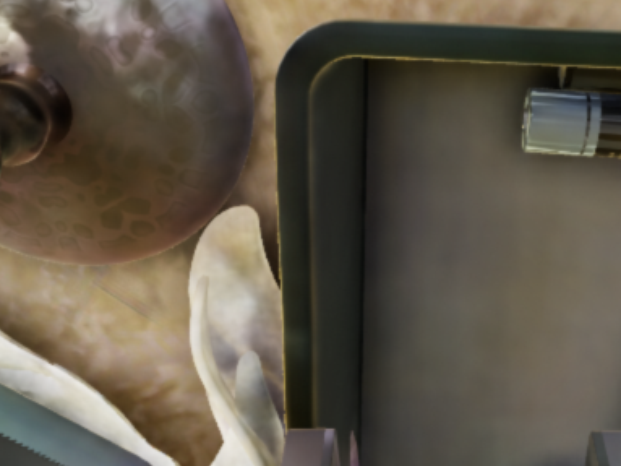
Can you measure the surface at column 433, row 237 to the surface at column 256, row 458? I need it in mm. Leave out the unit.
68

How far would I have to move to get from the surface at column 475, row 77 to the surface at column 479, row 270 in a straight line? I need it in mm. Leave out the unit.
50

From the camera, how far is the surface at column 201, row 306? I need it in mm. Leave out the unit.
210

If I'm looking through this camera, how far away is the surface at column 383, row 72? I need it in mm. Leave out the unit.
193

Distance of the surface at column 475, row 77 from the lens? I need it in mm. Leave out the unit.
190

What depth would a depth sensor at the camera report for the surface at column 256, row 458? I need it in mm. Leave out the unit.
204

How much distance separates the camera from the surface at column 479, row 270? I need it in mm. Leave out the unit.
211

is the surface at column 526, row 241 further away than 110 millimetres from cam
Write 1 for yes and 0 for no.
1

